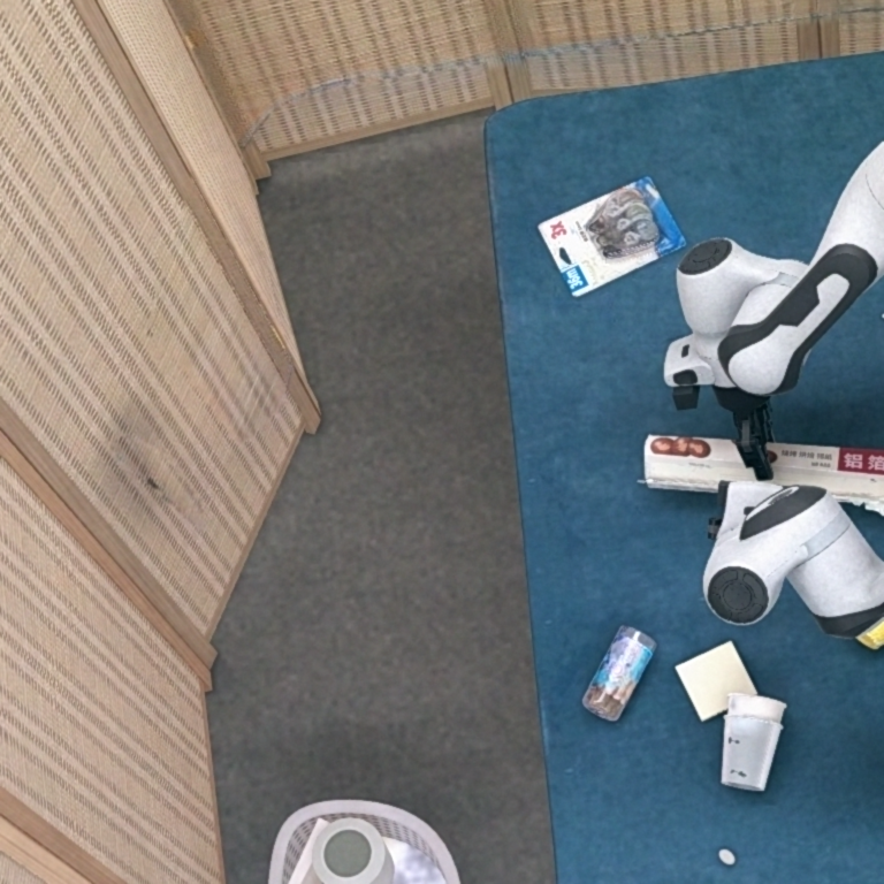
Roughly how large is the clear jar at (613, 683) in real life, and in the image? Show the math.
Physical size: about 10.6 cm
Edges: (597, 714), (636, 641)
Apparent size = sqrt((636 - 597)^2 + (714 - 641)^2) = 83 px
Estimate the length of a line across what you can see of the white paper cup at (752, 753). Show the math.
Physical size: about 6.0 cm
Edges: (724, 748), (772, 757)
Apparent size = sqrt((772 - 724)^2 + (757 - 748)^2) = 49 px
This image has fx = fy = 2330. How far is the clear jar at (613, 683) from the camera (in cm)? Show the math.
Distance = focal length * physical size / apparent size = 2330 * 10.6 / 83 = 297.6 cm
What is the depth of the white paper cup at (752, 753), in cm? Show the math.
Distance = focal length * physical size / apparent size = 2330 * 6.0 / 49 = 285.3 cm
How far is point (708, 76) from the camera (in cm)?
330.1
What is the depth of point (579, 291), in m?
3.198
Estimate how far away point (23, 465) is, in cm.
299.3
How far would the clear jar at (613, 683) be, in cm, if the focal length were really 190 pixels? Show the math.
Distance = focal length * physical size / apparent size = 190 * 10.6 / 83 = 24.3 cm
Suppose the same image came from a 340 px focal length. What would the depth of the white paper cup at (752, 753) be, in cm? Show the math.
Distance = focal length * physical size / apparent size = 340 * 6.0 / 49 = 41.6 cm
